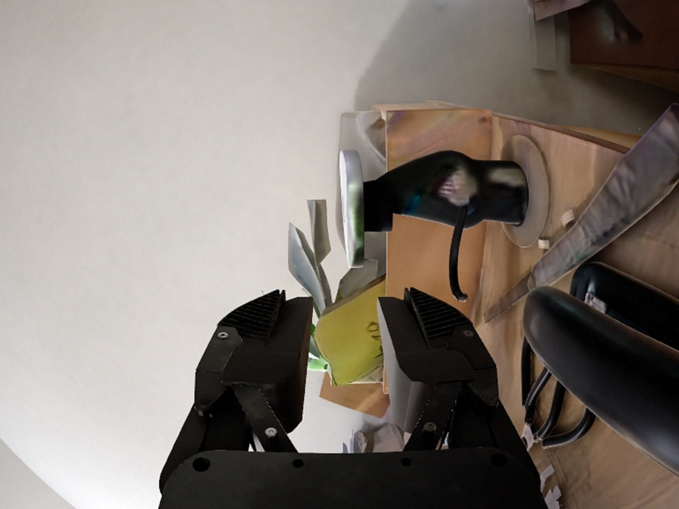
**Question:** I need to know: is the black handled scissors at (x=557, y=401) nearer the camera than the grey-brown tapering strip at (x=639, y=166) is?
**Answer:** no

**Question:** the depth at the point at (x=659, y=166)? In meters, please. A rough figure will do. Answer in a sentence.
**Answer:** The distance between the lens and the point at (x=659, y=166) is 0.10 m.

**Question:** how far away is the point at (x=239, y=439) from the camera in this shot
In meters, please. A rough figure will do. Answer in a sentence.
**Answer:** Along the camera's viewing axis, the point at (x=239, y=439) is 0.09 m out.

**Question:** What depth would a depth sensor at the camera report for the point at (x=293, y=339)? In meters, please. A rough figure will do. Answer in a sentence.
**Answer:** The z-distance from the camera to the point at (x=293, y=339) is 0.14 m.

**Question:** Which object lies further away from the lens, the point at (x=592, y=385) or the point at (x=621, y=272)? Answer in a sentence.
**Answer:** Between the point at (x=592, y=385) and the point at (x=621, y=272), the object deeper in the scene is the point at (x=621, y=272).

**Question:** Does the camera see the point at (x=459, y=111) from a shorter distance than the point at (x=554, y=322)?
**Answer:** no

